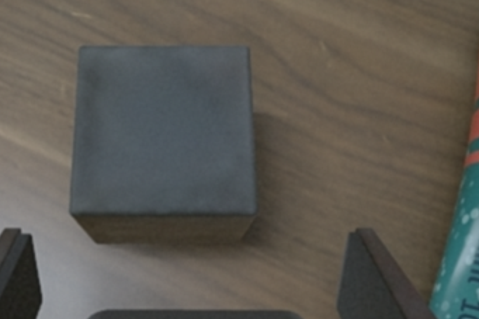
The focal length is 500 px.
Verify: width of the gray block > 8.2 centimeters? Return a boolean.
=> False
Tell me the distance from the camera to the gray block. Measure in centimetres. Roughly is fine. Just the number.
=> 15
